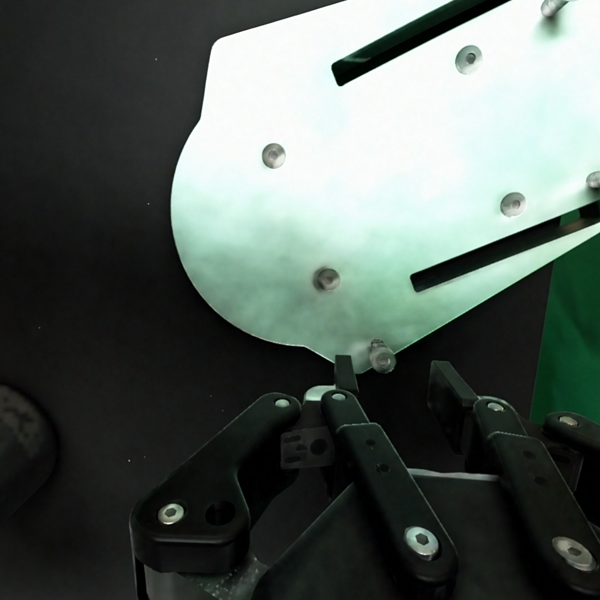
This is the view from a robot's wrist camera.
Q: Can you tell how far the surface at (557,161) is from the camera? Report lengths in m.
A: 0.175 m.
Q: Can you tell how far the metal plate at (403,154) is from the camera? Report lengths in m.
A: 0.179 m.
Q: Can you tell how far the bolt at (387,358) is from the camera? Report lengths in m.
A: 0.183 m.
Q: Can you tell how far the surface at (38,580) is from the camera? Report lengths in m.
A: 0.294 m.
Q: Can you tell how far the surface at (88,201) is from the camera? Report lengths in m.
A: 0.216 m.
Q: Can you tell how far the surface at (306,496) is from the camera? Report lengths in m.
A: 0.256 m.
